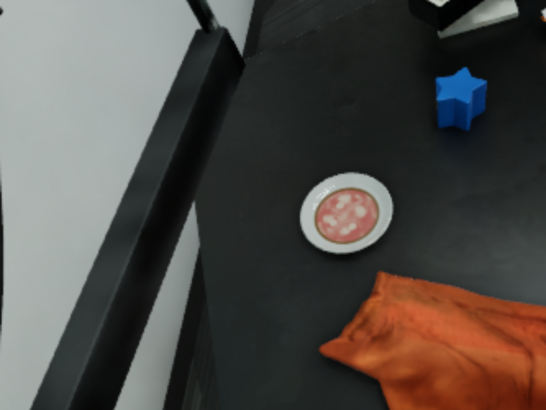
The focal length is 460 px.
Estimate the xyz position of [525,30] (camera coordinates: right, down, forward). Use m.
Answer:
(0.257, -0.175, 0.505)

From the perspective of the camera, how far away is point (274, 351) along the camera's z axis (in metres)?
0.41

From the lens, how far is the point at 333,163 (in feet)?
1.63

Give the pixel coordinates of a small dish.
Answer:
[327,210]

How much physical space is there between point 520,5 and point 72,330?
0.55 meters

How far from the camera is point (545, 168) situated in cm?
41.8

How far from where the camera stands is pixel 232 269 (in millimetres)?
467

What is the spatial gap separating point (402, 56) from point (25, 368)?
31.03 inches

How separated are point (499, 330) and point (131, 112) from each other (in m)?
1.00

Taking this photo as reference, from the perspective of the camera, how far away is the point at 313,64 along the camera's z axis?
58.5 centimetres

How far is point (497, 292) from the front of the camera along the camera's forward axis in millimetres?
374

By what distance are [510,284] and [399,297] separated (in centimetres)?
8.8

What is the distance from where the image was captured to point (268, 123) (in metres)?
0.56

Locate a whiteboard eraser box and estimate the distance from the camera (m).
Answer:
(450, 5), 0.486 m

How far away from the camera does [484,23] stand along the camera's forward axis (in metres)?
0.52

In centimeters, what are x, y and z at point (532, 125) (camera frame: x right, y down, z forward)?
(23.6, -6.9, 44.4)
